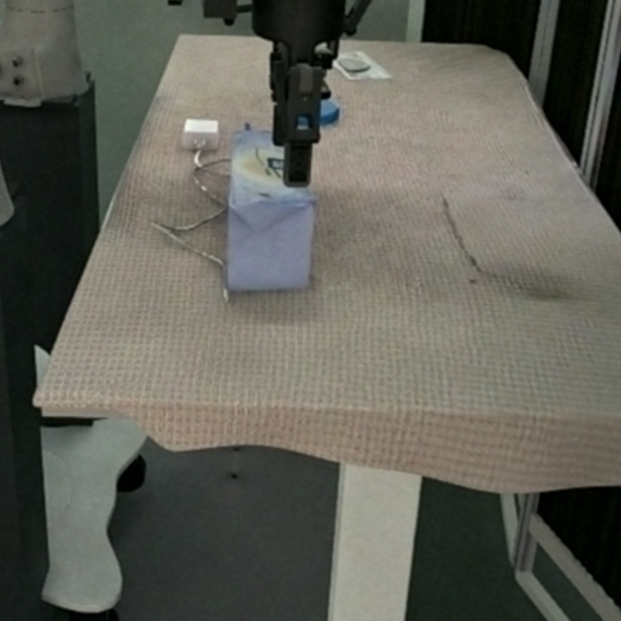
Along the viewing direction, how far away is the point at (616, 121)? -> Roughly 1.44 meters from the viewpoint.
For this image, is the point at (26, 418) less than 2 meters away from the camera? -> Yes.
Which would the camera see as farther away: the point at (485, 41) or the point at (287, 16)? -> The point at (485, 41), it's more distant.
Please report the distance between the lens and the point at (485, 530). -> Approximately 1.98 meters.
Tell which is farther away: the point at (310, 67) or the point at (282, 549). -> The point at (282, 549) sits farther back.
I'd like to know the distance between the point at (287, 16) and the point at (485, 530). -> Roughly 1.37 meters in a straight line.
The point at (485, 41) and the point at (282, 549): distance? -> Estimated: 1.04 meters.
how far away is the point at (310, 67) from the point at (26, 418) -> Close to 0.80 meters.
